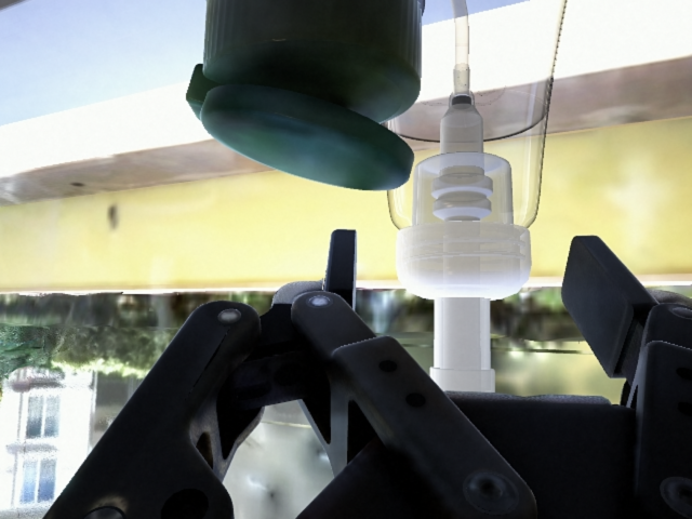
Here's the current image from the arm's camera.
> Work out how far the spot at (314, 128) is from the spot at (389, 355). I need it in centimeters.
approximately 4.6 centimeters
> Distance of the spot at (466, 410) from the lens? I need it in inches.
approximately 3.7 inches
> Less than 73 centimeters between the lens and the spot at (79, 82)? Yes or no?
yes
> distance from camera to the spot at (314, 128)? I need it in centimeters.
approximately 6.5 centimeters
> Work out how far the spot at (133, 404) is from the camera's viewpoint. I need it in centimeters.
approximately 9.1 centimeters
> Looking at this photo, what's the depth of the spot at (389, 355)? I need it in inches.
approximately 3.8 inches
